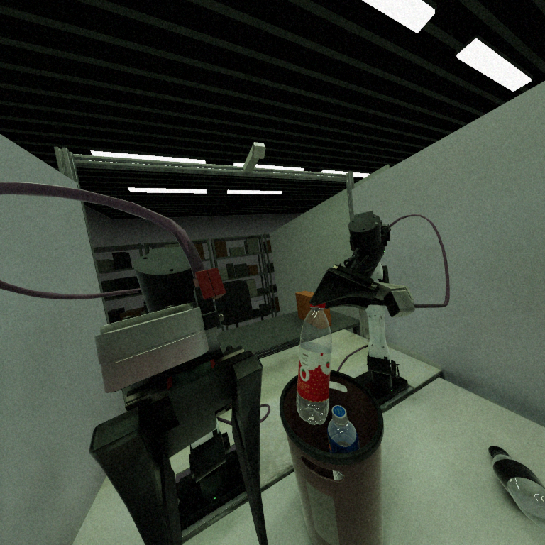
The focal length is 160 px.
Straight-line distance, the clear plastic bottle @ (526, 494) to the spot at (196, 342)?
Looks like 0.671 m.

Straight-line distance, the spot at (142, 402) to the spot at (467, 266)?
Looks like 0.896 m.

Straight-line distance, the spot at (296, 468) to the spot at (216, 516)?
Looks like 0.255 m.

Straight-line distance, the spot at (13, 300) to the spot at (398, 336)?
Looks like 1.282 m.

Of the two, the spot at (216, 516) and the spot at (142, 402), which is closest to the camera?
the spot at (142, 402)

How much distance separates the camera from the spot at (467, 266)?
I'd estimate 0.568 m.

Which sits closer to the camera, the spot at (398, 336) or the clear plastic bottle @ (526, 494), in this frame?
The clear plastic bottle @ (526, 494), by the look of it.

What's the distance to the spot at (13, 300) from the camera position?
Depth: 0.322 m.

